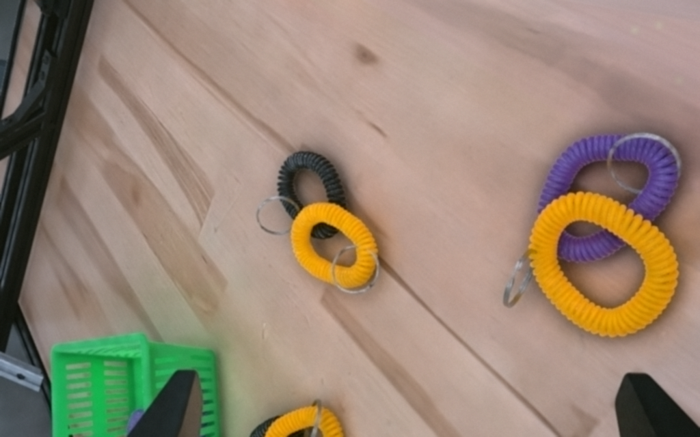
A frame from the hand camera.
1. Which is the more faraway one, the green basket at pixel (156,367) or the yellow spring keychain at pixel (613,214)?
It would be the green basket.
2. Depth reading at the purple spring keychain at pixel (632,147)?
Around 242 millimetres.
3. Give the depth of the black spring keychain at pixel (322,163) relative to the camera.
Roughly 367 millimetres from the viewpoint.
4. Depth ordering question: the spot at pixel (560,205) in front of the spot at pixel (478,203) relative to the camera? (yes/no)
Yes
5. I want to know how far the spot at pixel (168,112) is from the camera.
The depth is 519 millimetres.
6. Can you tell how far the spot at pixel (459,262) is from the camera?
The depth is 310 millimetres.
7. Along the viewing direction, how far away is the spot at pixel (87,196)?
I'd say 628 millimetres.
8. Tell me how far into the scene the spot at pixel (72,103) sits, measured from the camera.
Approximately 665 millimetres.
